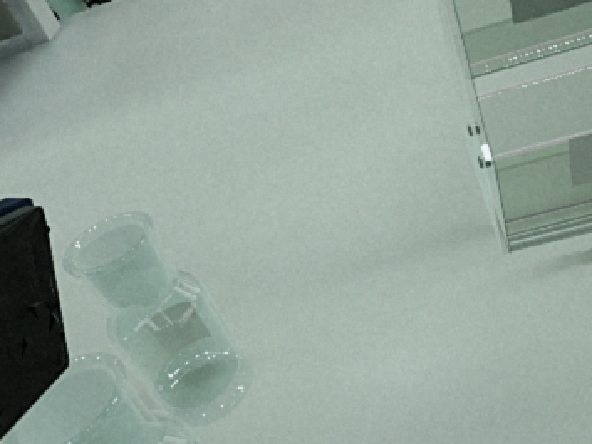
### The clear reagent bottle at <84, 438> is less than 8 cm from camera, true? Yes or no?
No

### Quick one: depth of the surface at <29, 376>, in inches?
Roughly 3 in.

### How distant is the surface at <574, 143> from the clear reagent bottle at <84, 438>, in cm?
It comes to 21 cm.

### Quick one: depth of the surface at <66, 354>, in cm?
Around 10 cm.

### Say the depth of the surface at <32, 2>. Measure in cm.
Roughly 97 cm from the viewpoint.

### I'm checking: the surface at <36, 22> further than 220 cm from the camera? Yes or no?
No

